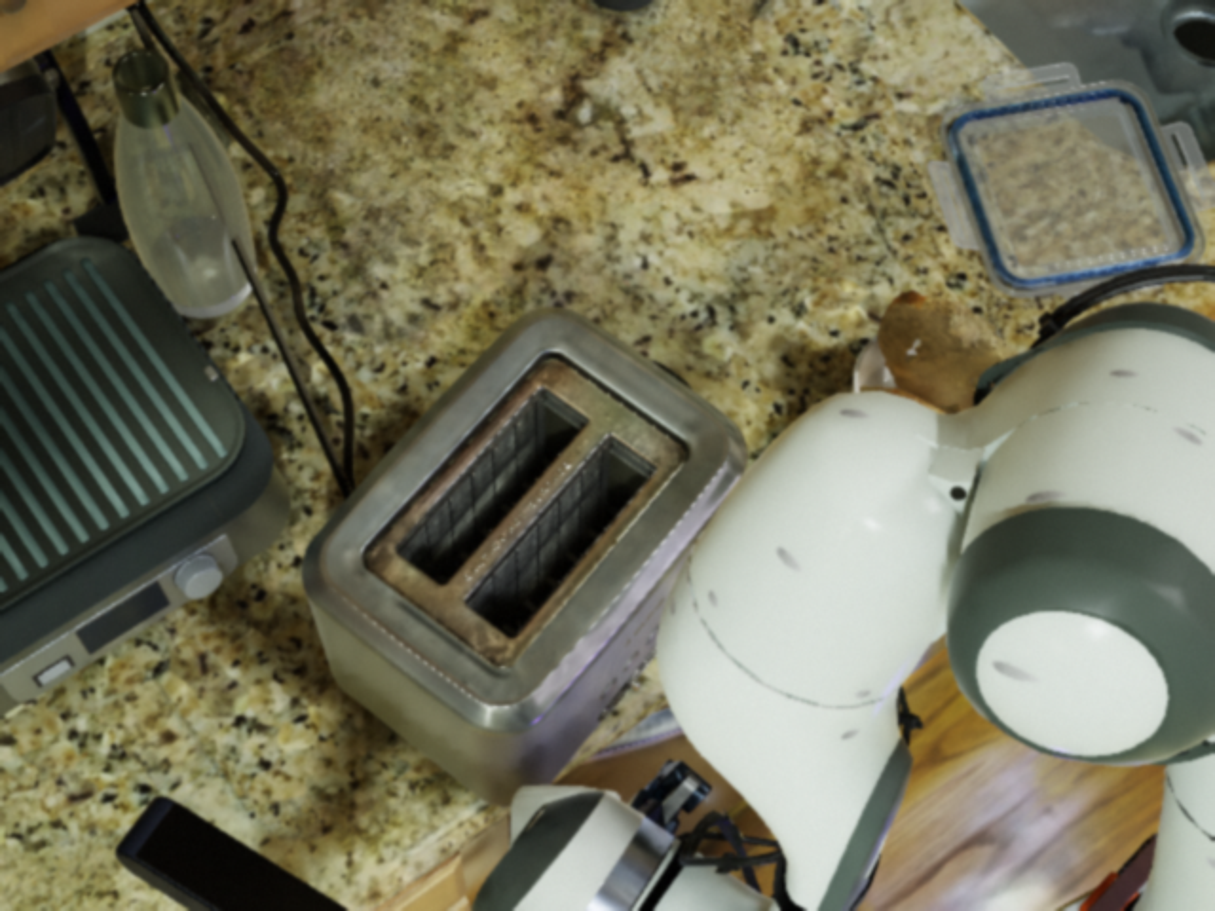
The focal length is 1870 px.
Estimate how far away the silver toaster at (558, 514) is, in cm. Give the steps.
Real span ≈ 29.8 cm
Endpoints: (383, 723), (677, 373)
Span in the image = sqrt((677 - 383)^2 + (723 - 373)^2) = 457 px
Distance = focal length * real span / span in the image = 1870 * 29.8 / 457 = 121.9 cm
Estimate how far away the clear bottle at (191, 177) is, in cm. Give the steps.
Real span ≈ 8.1 cm
Endpoints: (120, 201), (231, 164)
Span in the image = sqrt((231 - 120)^2 + (201 - 164)^2) = 117 px
Distance = focal length * real span / span in the image = 1870 * 8.1 / 117 = 129.5 cm
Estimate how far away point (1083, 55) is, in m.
1.87
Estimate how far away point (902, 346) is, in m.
1.35
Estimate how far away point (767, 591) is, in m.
0.77
